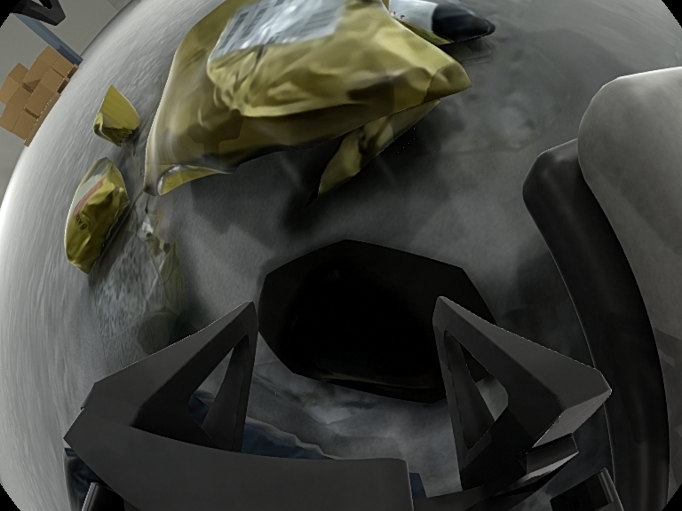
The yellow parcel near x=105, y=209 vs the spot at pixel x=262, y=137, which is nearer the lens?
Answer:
the spot at pixel x=262, y=137
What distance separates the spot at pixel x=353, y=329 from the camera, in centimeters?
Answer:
22.6cm
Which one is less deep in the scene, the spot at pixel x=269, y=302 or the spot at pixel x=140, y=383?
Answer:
the spot at pixel x=140, y=383
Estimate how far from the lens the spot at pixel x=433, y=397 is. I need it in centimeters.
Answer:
20.8cm
